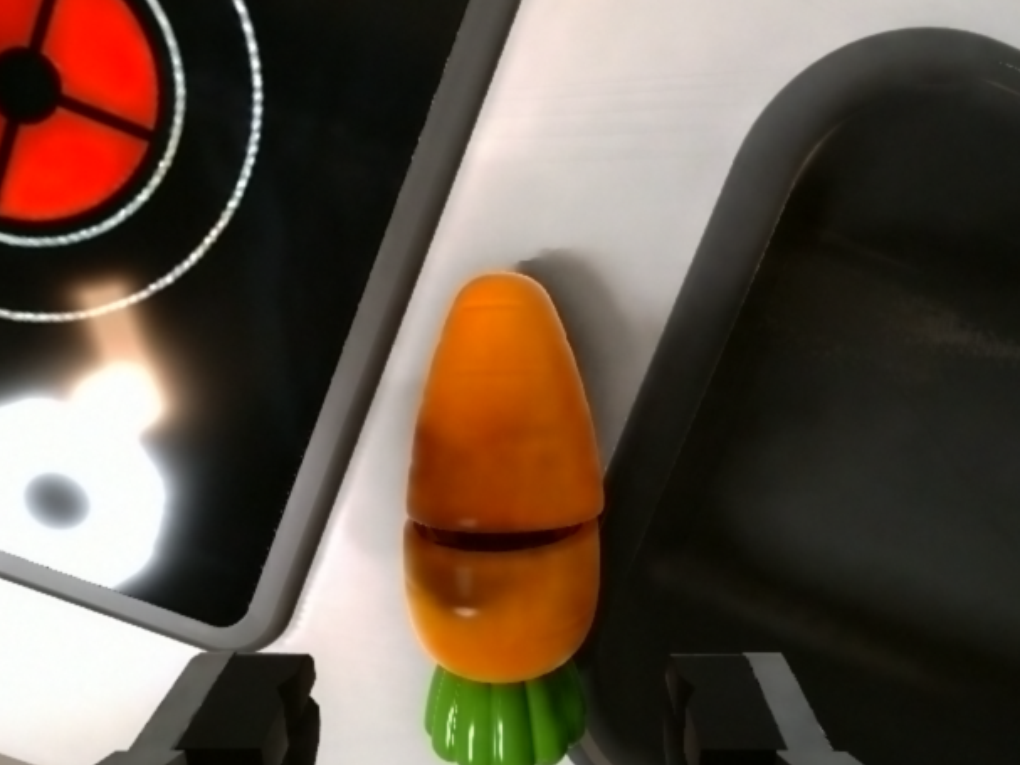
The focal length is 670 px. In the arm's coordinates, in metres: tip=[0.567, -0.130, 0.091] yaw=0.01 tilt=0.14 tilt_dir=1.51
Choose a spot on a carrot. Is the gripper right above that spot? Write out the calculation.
Carrot: at (508, 456)
Going straight down, the gripper lands at: (496, 625)
Gap right in the picture ~ 0.002 m
Gap up in the picture ~ 0.028 m
Picture right, in the arm's axes = (cos(yaw), sin(yaw)) = (cos(0.01), sin(0.01)) = (1.000, 0.010)
Picture up, in the arm's axes = (-sin(yaw), cos(yaw)) = (-0.010, 1.000)
Move = gap right * picture right + gap up * picture up = 0.002 * (1.000, 0.010) + 0.028 * (-0.010, 1.000) = (0.002, 0.028) m
Target = tip + move = (0.567, -0.130) + (0.002, 0.028) = (0.569, -0.102) m
Length of the move = sqrt(0.002**2 + 0.028**2) = 0.028 m
Lined up (within 0.02 m)? 0.028 >= 0.02, so no
